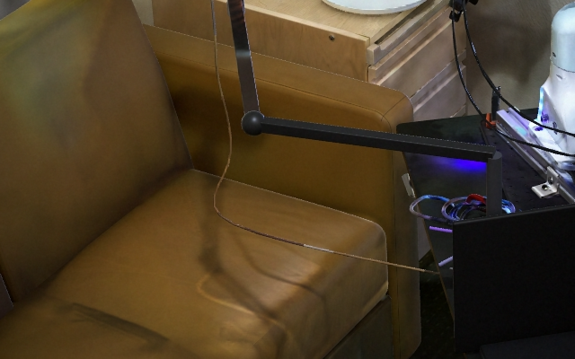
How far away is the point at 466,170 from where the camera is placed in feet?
12.405

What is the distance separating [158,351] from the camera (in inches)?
150.39

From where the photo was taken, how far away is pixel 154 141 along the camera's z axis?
4.288 metres

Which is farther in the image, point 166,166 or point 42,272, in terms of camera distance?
point 166,166

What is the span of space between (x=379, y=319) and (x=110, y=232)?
576 mm

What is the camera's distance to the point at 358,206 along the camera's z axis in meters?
4.195

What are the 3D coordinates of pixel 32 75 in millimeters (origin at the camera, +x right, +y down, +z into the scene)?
(-494, -201, 4034)

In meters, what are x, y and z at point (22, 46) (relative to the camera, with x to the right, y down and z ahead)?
(-0.511, -0.258, 4.020)

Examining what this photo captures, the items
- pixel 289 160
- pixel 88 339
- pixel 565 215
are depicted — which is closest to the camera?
pixel 565 215

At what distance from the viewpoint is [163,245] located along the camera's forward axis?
4104 mm

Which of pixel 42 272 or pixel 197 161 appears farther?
pixel 197 161

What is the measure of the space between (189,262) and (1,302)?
372 mm

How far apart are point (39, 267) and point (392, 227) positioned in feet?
2.323

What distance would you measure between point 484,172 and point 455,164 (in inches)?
2.35

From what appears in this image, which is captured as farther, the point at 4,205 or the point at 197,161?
the point at 197,161

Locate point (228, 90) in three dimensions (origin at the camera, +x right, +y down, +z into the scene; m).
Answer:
(-0.120, -0.182, 4.239)

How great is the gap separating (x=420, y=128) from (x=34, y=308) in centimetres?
81.0

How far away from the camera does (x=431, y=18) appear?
4418 mm

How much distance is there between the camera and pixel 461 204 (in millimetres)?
3655

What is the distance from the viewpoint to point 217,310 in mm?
3914

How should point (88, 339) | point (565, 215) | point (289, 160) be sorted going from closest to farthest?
point (565, 215) < point (88, 339) < point (289, 160)

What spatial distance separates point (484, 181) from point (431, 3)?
2.532 feet

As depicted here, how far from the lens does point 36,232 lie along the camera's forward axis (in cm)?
402.6
